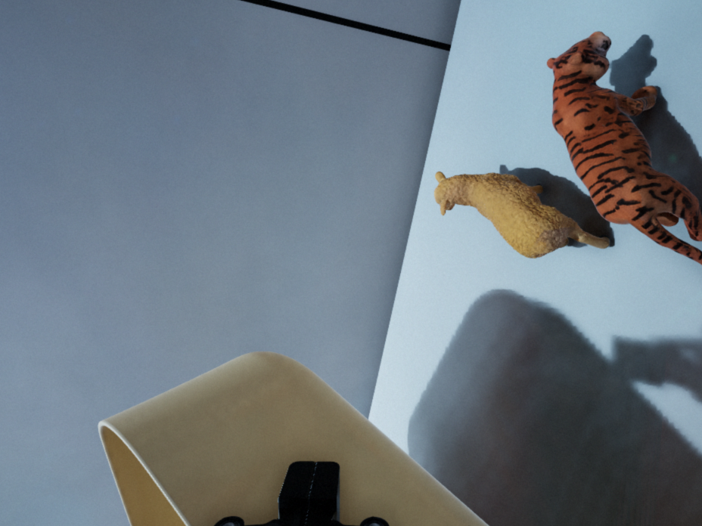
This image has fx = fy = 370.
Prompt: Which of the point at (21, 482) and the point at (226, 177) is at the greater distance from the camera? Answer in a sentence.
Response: It would be the point at (21, 482).

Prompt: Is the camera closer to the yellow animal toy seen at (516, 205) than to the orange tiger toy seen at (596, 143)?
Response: No

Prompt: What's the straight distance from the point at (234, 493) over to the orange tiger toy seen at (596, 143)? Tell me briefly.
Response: Close to 188 millimetres.

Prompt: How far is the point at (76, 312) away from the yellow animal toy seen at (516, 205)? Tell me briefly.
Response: Around 357 millimetres.

